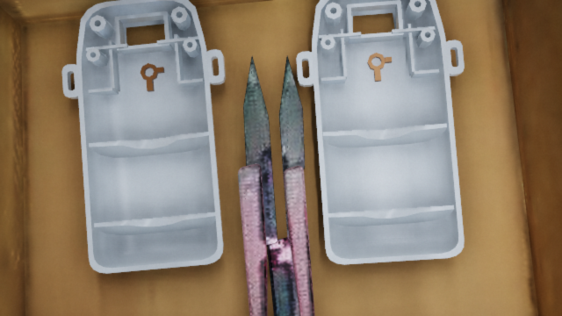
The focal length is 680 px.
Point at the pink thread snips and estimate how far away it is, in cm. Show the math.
Position in the image: (294, 258)
Opposite edges: (239, 188), (304, 184)
Size in pixels = √((304 - 239)² + (188 - 184)²) = 65 px
Physical size ≈ 2.1 cm
Depth = focal length × physical size / size in pixels = 680 × 2.1 / 65 = 22.0 cm
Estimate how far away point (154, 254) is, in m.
0.22
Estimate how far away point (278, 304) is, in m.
0.22
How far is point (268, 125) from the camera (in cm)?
22.4
